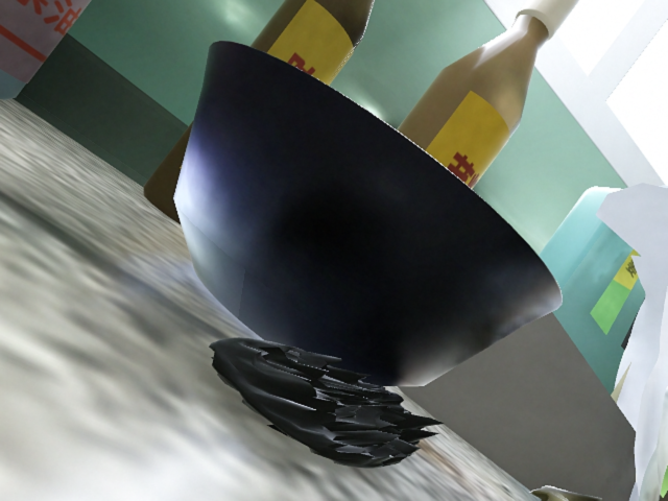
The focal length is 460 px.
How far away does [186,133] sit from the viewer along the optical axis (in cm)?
32.2

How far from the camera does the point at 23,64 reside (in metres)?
0.279

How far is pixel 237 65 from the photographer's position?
16.8 centimetres

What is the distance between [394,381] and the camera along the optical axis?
19.5 centimetres

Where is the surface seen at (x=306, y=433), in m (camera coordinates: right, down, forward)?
(-0.007, 0.044, 0.111)

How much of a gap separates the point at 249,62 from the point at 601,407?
11.53 inches

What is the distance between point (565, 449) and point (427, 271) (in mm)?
216

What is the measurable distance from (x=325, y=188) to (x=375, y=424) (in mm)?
77

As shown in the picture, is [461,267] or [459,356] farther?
[459,356]

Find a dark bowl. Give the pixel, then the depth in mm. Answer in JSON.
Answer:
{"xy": [392, 273], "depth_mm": 157}

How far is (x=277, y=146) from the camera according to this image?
156mm

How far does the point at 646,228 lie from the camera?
1.071 feet

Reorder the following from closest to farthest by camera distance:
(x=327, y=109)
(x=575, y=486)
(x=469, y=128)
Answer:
(x=327, y=109) < (x=575, y=486) < (x=469, y=128)

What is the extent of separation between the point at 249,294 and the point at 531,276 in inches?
4.07

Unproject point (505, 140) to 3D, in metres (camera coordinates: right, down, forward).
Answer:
(0.135, -0.087, 0.364)

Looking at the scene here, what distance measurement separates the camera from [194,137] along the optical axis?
19.5 cm

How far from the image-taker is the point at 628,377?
0.384 meters

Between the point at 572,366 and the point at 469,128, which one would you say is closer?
the point at 572,366
